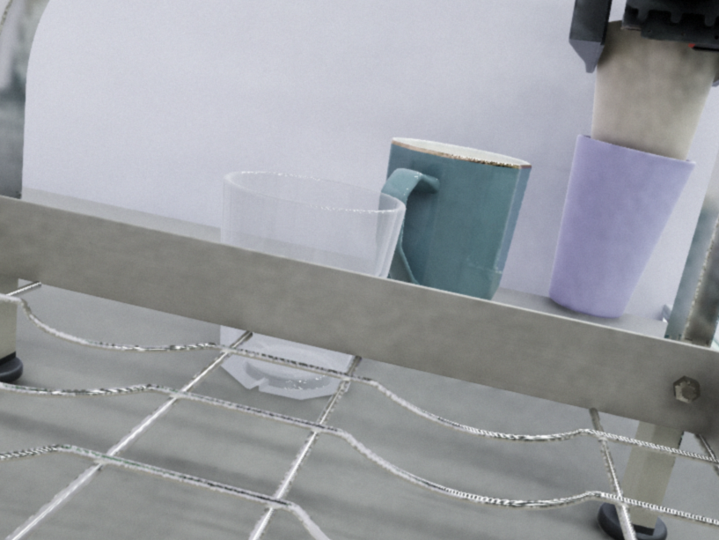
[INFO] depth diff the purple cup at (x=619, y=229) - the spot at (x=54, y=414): 24 cm
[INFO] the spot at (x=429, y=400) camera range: 34 cm
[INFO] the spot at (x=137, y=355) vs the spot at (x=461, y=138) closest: The spot at (x=137, y=355)
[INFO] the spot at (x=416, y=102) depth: 63 cm
